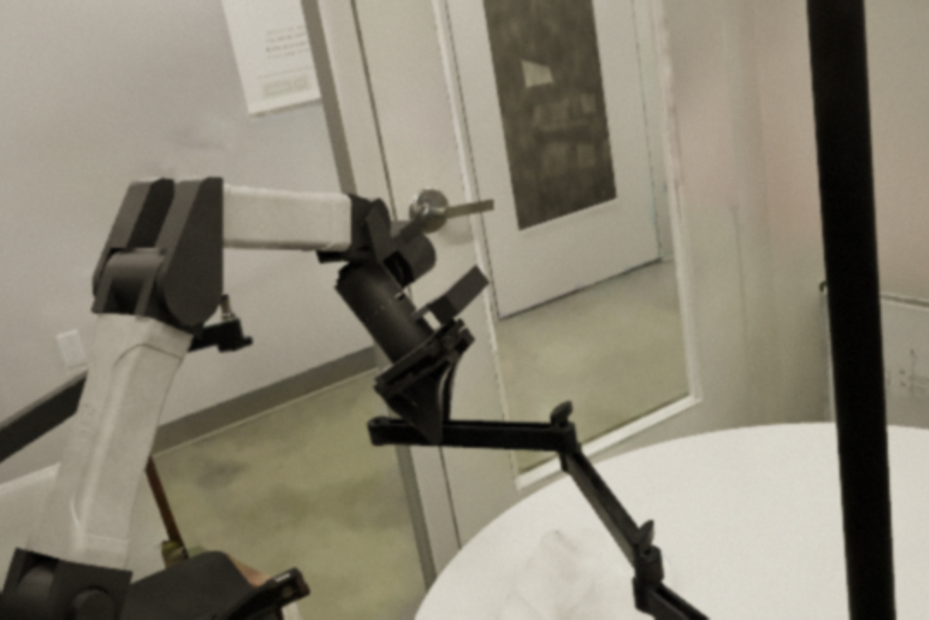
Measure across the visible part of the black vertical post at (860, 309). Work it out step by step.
True span ≈ 2.8 cm
Opposite edges: (827, 311), (880, 308)
Apparent span = √((880 − 827)² + (311 − 308)²) = 53 px
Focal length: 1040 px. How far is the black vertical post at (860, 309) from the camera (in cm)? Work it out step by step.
Depth = focal length × true span / apparent span = 1040 × 2.8 / 53 = 54.9 cm
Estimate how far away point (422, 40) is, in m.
1.946
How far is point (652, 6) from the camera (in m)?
2.268
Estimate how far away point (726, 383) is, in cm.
258.8
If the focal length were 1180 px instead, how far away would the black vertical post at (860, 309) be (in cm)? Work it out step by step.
Depth = focal length × true span / apparent span = 1180 × 2.8 / 53 = 62.3 cm
